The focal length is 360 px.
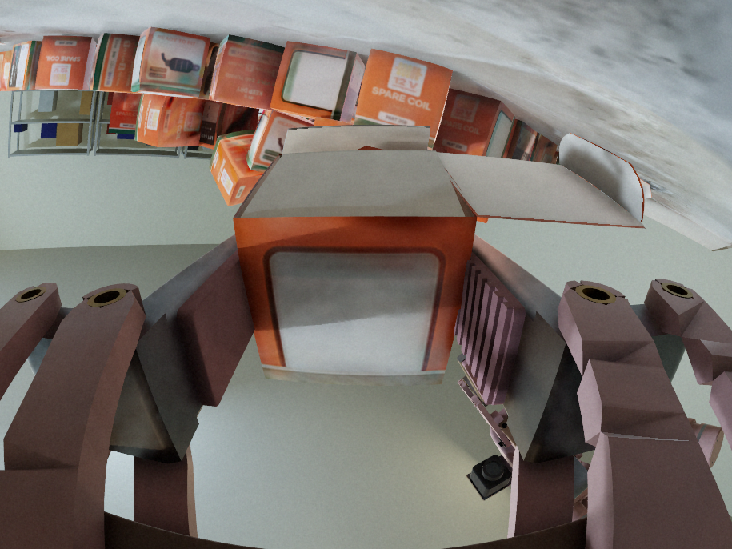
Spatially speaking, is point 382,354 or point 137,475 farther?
point 382,354

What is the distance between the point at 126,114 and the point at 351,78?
0.880 feet

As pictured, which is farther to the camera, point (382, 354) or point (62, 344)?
point (382, 354)

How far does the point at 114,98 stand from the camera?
0.28m

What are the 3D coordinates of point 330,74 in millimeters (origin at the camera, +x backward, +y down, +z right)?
(-200, -127, -22)

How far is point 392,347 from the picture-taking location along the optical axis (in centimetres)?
8.3

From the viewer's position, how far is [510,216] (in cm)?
6.7

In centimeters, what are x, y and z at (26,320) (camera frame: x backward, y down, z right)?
(-3.1, 0.6, -4.5)

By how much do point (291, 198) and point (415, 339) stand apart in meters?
0.04

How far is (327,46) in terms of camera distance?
0.19 metres

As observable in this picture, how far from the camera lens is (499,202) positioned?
0.07m

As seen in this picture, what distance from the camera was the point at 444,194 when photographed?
7.1 cm

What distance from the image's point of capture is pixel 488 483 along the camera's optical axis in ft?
0.72

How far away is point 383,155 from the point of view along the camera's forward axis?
0.08 m

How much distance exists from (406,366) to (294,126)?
0.22 meters

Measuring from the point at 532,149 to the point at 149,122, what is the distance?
1.167 ft

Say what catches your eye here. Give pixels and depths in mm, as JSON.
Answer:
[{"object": "orange box", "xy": [372, 221], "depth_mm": 66}]

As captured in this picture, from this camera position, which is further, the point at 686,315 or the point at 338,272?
the point at 338,272
